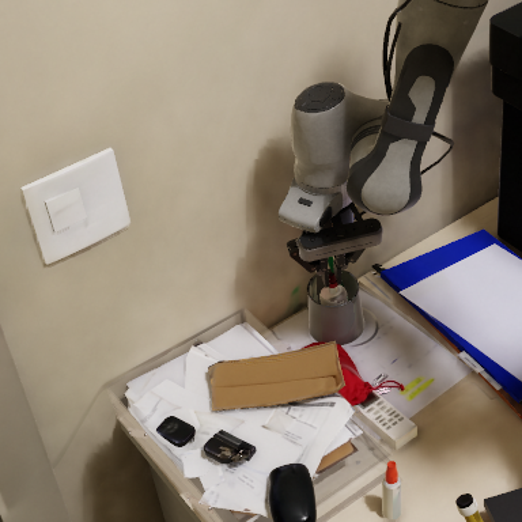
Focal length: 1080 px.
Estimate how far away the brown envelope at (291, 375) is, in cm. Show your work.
Actual size ~ 19.6 cm
Edge pixels: (212, 389), (340, 367)
Apparent size = sqrt((340 - 212)**2 + (389 - 367)**2) = 130 px
Depth = focal length * actual size / apparent size = 1080 * 19.6 / 130 = 162.8 cm
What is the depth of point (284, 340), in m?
1.782
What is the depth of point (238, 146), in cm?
157.0
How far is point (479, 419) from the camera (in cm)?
163.5
